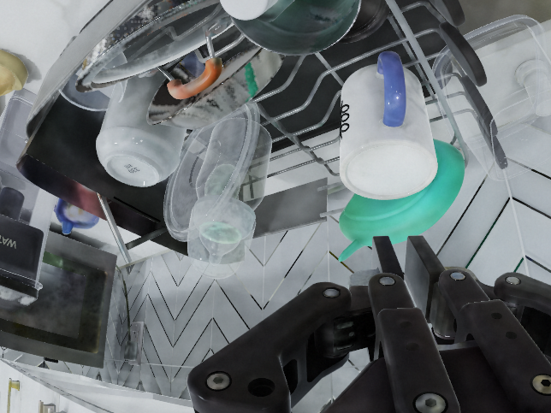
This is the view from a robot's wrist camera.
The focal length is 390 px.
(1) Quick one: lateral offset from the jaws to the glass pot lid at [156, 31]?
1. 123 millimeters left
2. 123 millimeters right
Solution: 1
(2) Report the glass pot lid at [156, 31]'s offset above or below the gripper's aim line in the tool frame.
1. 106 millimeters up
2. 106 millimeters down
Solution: 1
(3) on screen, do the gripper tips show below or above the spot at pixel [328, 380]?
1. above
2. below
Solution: 1
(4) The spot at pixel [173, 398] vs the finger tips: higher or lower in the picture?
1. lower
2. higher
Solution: 1
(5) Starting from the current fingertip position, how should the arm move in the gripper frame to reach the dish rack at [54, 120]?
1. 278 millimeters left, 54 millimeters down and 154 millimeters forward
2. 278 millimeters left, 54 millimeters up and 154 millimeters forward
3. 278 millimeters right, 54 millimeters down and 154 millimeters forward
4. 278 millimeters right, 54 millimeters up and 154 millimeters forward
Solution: 2
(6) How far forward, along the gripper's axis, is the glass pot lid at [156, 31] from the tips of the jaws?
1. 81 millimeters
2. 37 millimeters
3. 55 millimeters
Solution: 3
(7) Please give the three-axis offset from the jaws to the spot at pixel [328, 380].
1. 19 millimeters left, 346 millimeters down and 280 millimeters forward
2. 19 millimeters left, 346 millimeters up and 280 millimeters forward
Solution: 1
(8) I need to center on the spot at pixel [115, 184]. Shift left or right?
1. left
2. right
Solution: 1
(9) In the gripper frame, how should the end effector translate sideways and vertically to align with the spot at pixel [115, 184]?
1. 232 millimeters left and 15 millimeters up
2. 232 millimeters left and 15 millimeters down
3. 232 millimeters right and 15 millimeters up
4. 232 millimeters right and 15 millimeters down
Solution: 2
